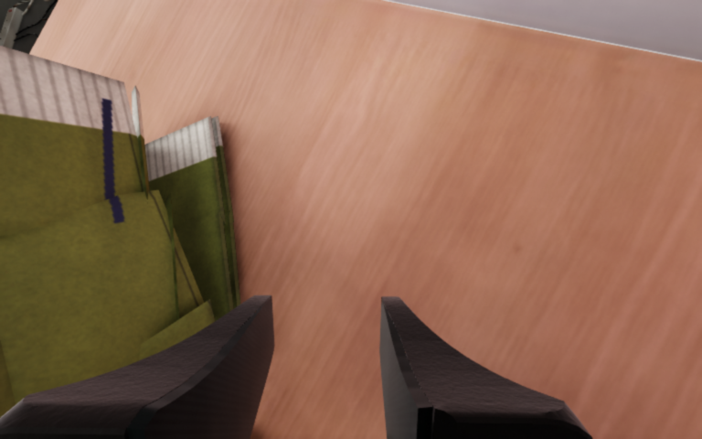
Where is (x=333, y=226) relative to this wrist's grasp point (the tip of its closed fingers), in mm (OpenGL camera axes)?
(-3, 30, -96)

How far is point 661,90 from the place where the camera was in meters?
0.167

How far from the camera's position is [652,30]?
16.6 cm

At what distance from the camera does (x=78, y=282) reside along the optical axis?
154 millimetres

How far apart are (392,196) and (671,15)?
152mm

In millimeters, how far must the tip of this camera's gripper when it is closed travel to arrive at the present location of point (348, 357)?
88

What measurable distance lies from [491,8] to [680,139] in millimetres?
120

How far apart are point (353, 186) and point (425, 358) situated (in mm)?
152

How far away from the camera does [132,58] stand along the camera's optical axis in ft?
1.072

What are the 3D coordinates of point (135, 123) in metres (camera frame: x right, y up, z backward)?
(-0.129, 0.057, -0.205)

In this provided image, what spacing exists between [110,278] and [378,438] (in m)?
0.158

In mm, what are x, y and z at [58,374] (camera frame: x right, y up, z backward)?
(-118, -63, -139)

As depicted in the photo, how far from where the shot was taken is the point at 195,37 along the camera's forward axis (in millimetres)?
300

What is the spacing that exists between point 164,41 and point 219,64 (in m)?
0.080

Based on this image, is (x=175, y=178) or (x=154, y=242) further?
(x=175, y=178)

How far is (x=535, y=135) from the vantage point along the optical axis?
0.602 feet

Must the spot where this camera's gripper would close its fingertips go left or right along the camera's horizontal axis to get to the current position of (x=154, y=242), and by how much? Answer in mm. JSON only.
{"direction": "left", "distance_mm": 100}

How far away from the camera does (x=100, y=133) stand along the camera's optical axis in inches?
7.10

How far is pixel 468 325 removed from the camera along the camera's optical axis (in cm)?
17.7

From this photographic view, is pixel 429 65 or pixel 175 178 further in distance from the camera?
pixel 175 178

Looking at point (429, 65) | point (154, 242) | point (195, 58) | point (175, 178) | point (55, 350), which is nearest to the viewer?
point (55, 350)

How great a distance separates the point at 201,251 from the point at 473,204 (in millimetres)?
180

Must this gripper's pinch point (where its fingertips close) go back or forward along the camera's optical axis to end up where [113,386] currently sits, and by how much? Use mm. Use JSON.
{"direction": "back", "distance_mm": 62}

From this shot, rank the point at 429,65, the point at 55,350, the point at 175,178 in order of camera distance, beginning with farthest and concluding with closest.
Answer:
1. the point at 175,178
2. the point at 429,65
3. the point at 55,350

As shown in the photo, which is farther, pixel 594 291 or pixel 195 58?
pixel 195 58

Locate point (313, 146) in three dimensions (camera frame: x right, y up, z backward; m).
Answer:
(-0.025, 0.049, -0.233)

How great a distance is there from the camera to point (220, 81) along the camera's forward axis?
0.278 metres
